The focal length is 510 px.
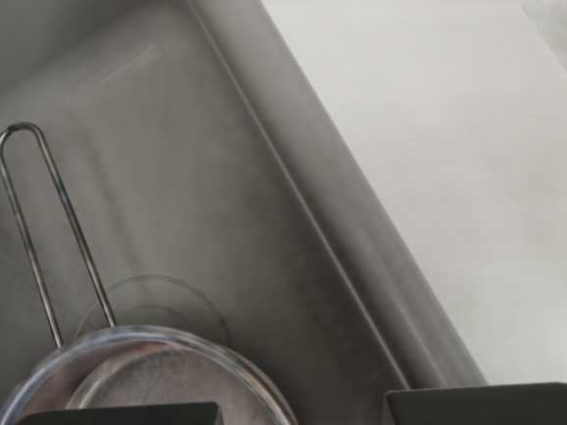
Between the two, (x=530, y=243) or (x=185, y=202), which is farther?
(x=185, y=202)

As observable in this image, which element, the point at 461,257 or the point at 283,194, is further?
the point at 283,194

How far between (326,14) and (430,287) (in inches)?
2.50

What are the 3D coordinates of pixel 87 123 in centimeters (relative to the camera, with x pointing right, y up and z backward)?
(-7.1, 3.2, -18.9)

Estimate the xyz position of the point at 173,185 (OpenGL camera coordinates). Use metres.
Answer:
(-0.038, 0.009, -0.180)

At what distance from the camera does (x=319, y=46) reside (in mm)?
114

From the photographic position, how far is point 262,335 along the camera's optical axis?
0.553ft

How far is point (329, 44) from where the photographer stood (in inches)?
4.47

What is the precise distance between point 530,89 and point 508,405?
79 mm

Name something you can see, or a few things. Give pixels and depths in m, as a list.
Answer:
- silver metal pot [121, 371]: 0.175 m

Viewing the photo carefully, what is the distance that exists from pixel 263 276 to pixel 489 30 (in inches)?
3.96

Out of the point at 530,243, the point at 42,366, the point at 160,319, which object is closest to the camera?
the point at 530,243

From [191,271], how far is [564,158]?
119 millimetres

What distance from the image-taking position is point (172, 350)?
0.566 feet

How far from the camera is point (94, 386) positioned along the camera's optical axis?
176 mm

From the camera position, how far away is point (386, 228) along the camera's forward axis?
101 mm

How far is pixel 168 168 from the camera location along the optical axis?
0.181m

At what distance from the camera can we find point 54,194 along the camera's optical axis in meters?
0.189
